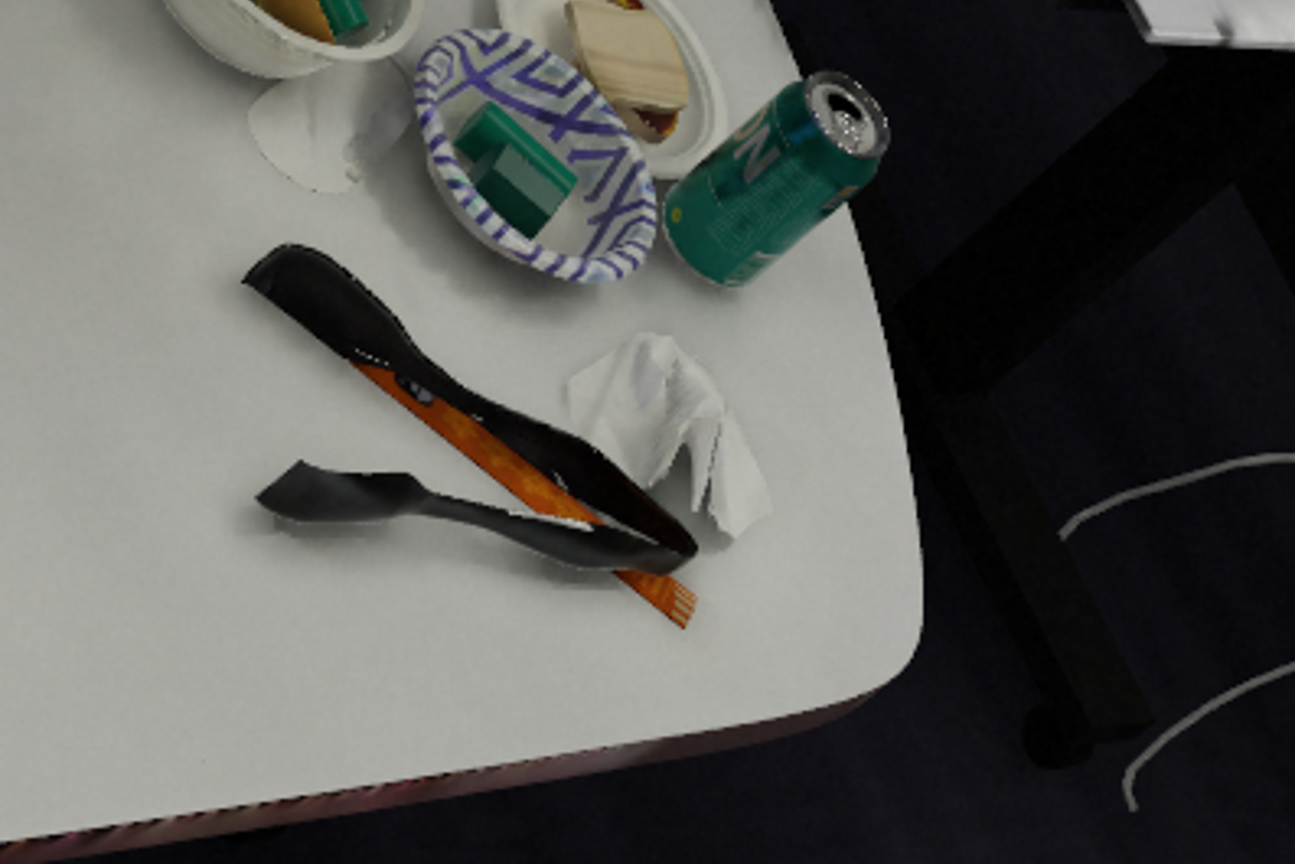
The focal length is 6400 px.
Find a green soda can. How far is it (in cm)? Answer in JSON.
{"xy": [745, 180], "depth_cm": 325.7}
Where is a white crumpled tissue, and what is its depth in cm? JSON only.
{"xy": [667, 392], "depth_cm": 321.8}
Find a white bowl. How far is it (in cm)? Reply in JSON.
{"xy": [229, 24], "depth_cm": 311.5}
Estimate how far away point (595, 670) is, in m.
3.068
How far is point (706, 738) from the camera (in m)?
3.107
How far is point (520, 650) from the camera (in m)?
3.041
